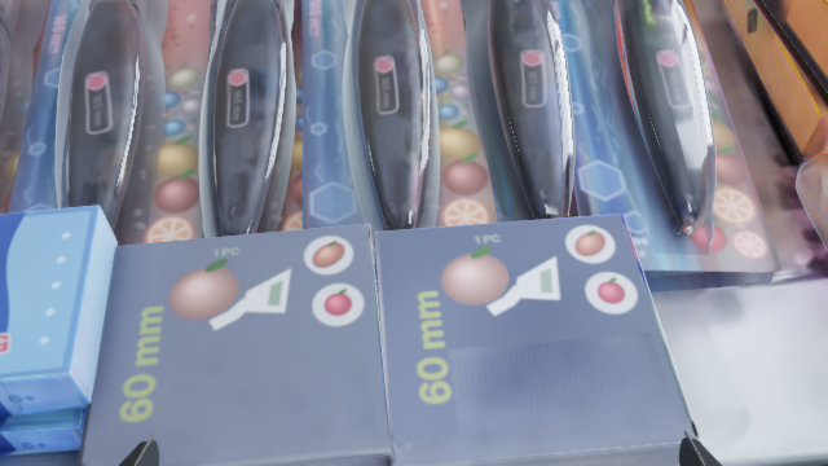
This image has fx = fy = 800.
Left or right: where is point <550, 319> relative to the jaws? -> Right.
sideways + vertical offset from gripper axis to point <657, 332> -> Right 2.8 inches, down 1.6 inches.
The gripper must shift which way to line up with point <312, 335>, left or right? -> Left.
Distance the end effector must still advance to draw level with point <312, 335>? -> 3.0 inches.
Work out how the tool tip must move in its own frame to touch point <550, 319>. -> Right 1.6 inches, down 1.5 inches, forward 3.2 inches.
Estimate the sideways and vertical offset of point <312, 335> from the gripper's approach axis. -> Left 1.2 inches, down 1.6 inches.
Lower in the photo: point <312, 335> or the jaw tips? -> The jaw tips.
